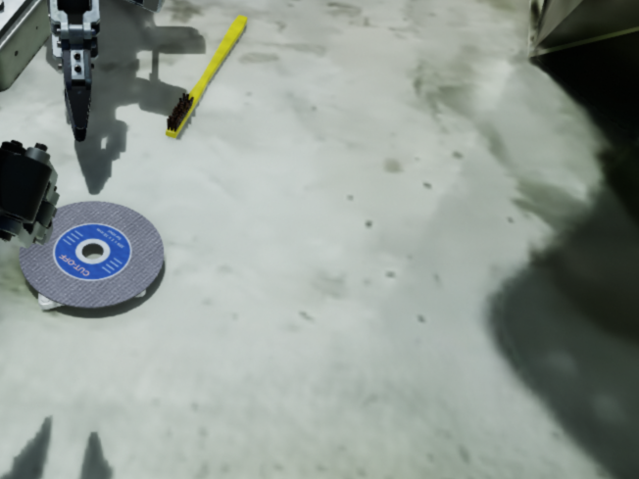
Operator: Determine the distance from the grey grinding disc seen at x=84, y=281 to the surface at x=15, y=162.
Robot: 281 mm
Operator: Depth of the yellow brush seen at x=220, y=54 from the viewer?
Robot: 823 mm
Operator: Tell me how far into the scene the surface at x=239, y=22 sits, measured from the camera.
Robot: 867 mm
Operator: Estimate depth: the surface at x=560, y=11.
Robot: 934 mm
